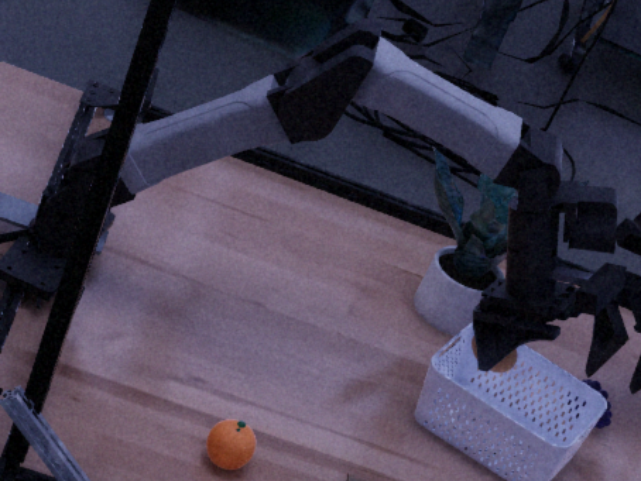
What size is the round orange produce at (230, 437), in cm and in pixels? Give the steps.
True span ~ 5.4 cm
Opposite edges: (230, 419), (230, 469)
Span in pixels = 469 - 419 = 50 px
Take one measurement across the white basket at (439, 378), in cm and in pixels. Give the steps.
True span ~ 20.3 cm
Opposite edges: (432, 358), (575, 451)
Span in pixels = sqrt((575 - 432)**2 + (451 - 358)**2) = 171 px
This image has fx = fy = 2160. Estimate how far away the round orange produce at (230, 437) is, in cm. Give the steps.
Distance = focal length * true span / span in pixels = 2160 * 5.4 / 50 = 233.3 cm
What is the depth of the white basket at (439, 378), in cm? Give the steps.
Distance = focal length * true span / span in pixels = 2160 * 20.3 / 171 = 256.4 cm
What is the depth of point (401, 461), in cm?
245.0
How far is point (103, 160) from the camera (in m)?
1.95
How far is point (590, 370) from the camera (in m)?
2.59
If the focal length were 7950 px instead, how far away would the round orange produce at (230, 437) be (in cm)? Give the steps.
Distance = focal length * true span / span in pixels = 7950 * 5.4 / 50 = 858.6 cm
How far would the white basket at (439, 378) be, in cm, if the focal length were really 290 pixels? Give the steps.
Distance = focal length * true span / span in pixels = 290 * 20.3 / 171 = 34.4 cm
